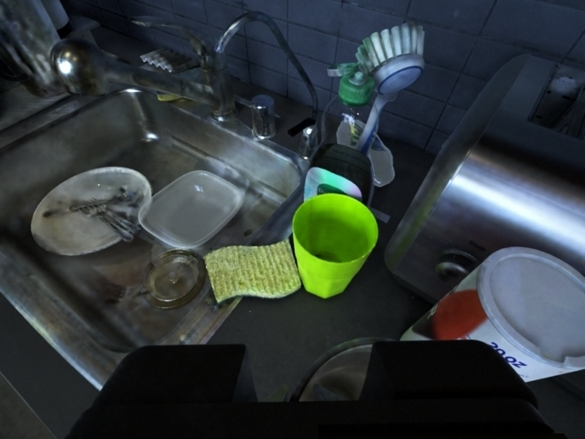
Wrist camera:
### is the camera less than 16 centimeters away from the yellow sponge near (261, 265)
no

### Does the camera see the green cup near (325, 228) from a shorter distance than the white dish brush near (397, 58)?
no

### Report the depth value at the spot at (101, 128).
Seen from the camera, the spot at (101, 128) lies at a depth of 64.1 centimeters.

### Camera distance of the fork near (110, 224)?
The distance between the lens and the fork near (110, 224) is 54.1 centimeters.

